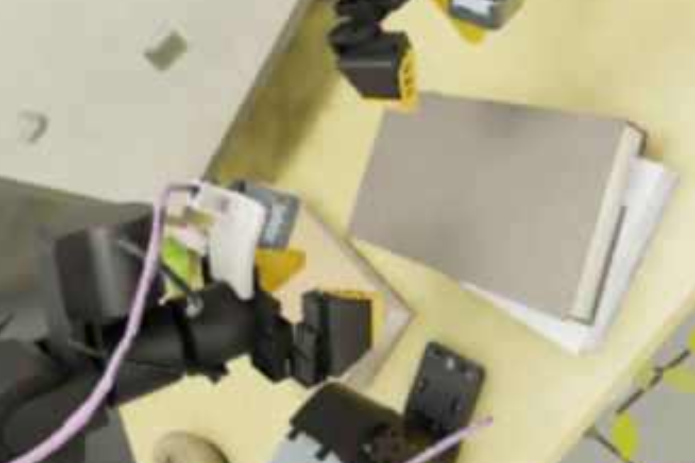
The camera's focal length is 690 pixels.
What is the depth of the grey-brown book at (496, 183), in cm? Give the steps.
Actual size ≈ 16.6 cm
Edges: (468, 284), (520, 104)
Apparent size = √((520 − 468)² + (284 − 104)²) = 187 px
Depth = focal length × actual size / apparent size = 690 × 16.6 / 187 = 61.3 cm
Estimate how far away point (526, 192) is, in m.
0.584
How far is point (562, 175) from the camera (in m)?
0.563
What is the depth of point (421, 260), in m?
0.647
